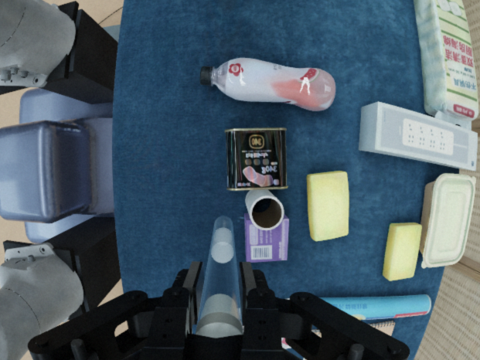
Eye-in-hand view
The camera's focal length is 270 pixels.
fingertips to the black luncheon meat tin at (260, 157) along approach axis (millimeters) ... 250
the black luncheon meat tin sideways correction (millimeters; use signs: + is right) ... 50
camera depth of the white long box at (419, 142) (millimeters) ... 369
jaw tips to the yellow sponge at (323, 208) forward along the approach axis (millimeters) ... 264
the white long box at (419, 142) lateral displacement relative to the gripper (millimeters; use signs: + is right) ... 321
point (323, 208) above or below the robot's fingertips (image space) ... above
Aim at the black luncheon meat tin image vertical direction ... up
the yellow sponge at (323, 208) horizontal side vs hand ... right
